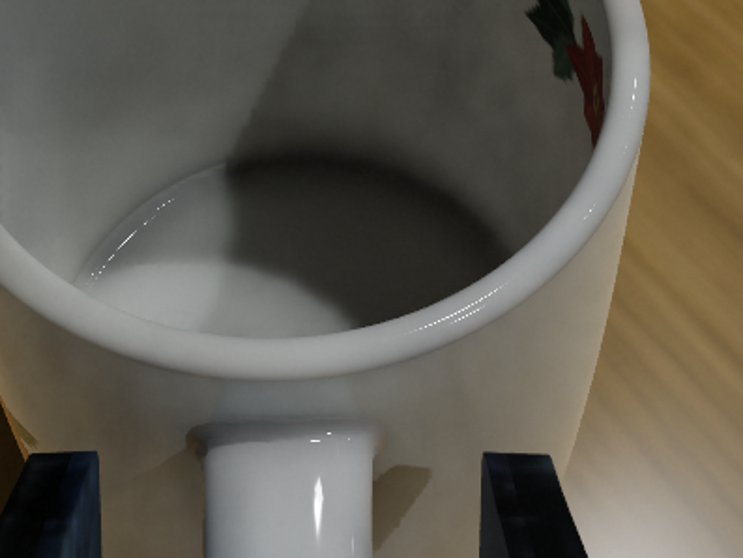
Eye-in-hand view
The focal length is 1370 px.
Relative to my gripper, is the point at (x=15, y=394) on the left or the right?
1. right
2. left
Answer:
2
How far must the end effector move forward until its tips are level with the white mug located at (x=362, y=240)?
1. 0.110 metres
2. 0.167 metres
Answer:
1
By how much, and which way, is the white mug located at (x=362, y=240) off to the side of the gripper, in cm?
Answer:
Right by 1.3 centimetres
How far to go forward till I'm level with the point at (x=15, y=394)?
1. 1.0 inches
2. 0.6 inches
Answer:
1
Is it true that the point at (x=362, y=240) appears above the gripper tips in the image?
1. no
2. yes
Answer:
2
